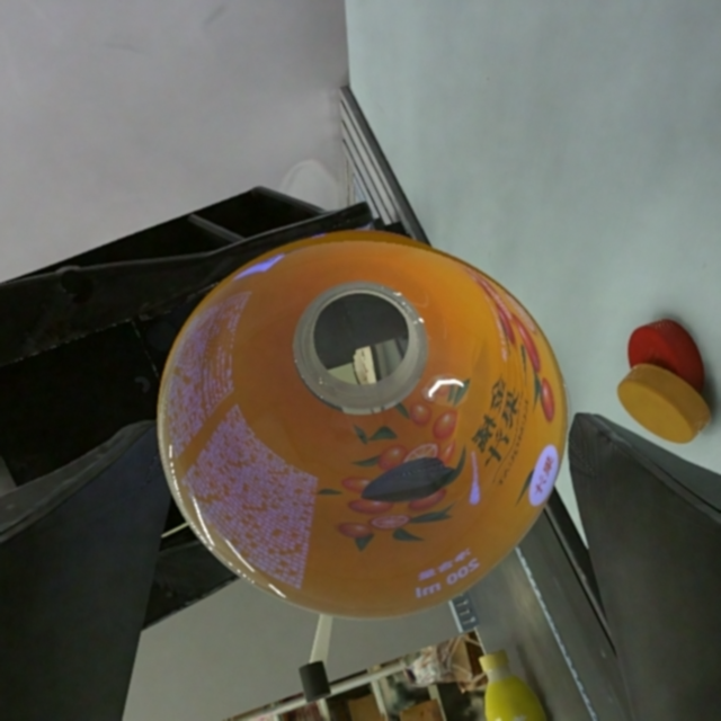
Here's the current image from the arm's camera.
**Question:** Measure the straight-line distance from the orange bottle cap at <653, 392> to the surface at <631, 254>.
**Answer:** Around 2.8 inches

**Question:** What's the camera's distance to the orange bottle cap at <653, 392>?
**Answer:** Around 11.5 inches

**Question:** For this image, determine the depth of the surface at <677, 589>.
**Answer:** Around 3.8 inches

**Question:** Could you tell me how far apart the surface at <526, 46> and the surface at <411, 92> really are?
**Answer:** Around 8.6 inches

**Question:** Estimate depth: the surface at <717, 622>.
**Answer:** Around 3.4 inches

